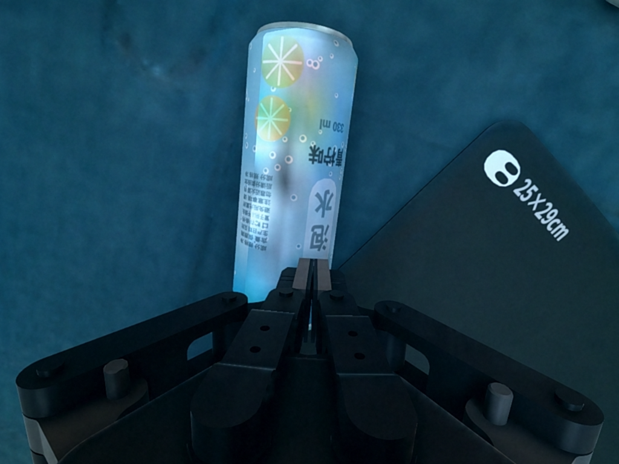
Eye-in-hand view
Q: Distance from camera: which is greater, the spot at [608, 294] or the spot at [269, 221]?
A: The spot at [608, 294]
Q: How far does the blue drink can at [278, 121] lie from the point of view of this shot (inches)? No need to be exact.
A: Roughly 6 inches
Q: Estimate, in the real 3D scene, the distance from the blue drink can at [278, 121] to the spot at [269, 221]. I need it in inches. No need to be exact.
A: Roughly 2 inches
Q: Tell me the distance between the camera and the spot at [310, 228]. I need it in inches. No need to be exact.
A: Roughly 6 inches
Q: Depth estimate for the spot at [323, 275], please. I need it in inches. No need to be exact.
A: Roughly 5 inches
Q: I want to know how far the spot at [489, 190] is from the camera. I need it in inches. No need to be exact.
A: Roughly 8 inches
